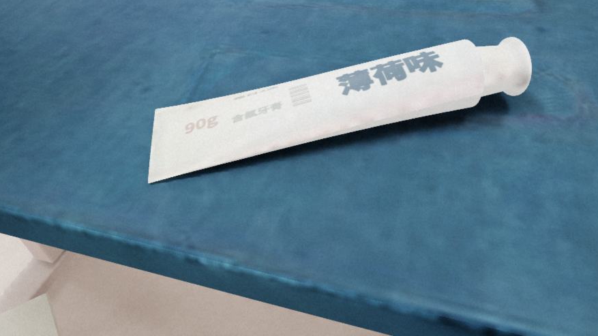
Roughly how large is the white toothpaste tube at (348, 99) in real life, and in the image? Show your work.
Actual size ≈ 15.8 cm
Endpoints: (151, 146), (484, 67)
Size in pixels = √((484 - 151)² + (146 - 67)²) = 342 px
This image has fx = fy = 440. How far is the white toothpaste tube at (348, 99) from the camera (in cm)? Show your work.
Distance from the camera = focal length × actual size / size in pixels = 440 × 15.8 / 342 = 20.3 cm
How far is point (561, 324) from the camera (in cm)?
14.0
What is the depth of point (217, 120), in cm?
20.6
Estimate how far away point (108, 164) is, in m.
0.199
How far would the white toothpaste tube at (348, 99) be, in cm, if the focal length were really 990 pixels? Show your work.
Distance from the camera = focal length × actual size / size in pixels = 990 × 15.8 / 342 = 45.7 cm
